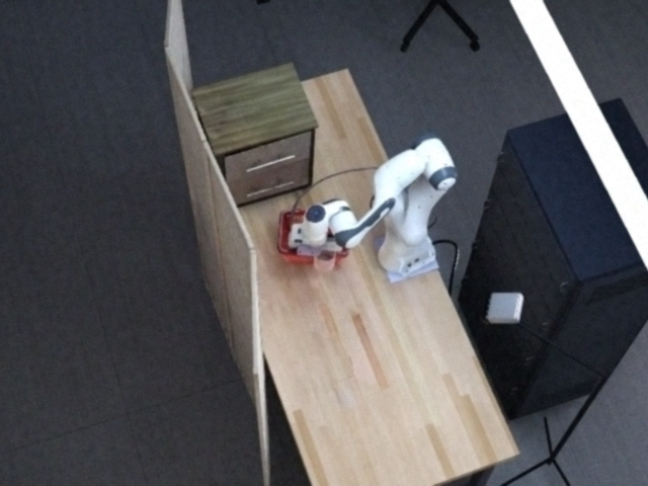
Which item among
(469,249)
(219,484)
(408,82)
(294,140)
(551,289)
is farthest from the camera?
(408,82)

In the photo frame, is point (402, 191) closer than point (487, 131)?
Yes

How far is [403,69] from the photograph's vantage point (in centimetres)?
604.0

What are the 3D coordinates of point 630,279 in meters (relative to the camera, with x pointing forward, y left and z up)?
(4.001, -1.050, -0.127)

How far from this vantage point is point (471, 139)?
5.855 meters

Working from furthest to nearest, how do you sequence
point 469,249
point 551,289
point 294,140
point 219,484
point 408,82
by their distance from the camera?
1. point 408,82
2. point 469,249
3. point 219,484
4. point 294,140
5. point 551,289

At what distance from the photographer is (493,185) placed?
14.466 feet

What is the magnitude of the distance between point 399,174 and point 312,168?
709mm

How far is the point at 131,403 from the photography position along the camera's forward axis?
5.192m

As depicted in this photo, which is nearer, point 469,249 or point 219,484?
point 219,484

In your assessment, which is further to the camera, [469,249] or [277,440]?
[469,249]

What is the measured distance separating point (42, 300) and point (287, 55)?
5.844ft

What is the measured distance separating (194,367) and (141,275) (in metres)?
0.526

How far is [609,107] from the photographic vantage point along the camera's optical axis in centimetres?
416.3

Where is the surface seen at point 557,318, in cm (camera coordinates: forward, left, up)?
(415.6, -83.0, -26.8)

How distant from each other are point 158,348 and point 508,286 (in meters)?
1.673

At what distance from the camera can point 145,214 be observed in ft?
18.454

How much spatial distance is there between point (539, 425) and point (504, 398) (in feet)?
0.771

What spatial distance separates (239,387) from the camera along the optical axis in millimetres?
5235

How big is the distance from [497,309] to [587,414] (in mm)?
1514

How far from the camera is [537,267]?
13.774 ft

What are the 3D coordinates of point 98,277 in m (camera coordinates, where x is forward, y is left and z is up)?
(5.467, 1.047, -0.162)

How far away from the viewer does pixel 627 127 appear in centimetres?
412.8
